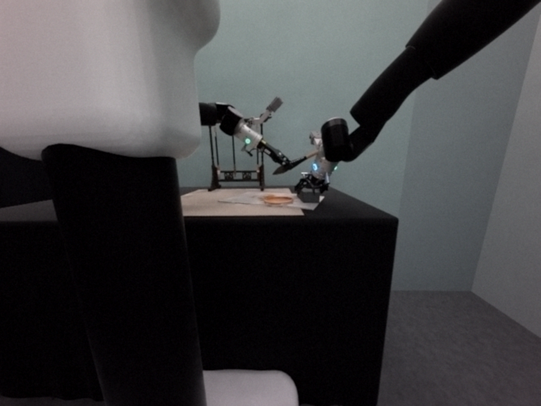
How far apart, point to point, are the white paper at <249, 197> and the beige mat at <197, 201>?
A) 7.6 inches
B) 21.3 inches
C) 12.7 inches
D) 4.5 inches
A
In terms of depth, which comes first from the camera: the spot at pixel <504, 176> or the beige mat at <197, 201>?
A) the beige mat at <197, 201>
B) the spot at pixel <504, 176>
A
Compute the depth of the dark brown wooden brush rack at <215, 177> in camera coordinates.
A) 37.9 inches
B) 20.3 inches
A
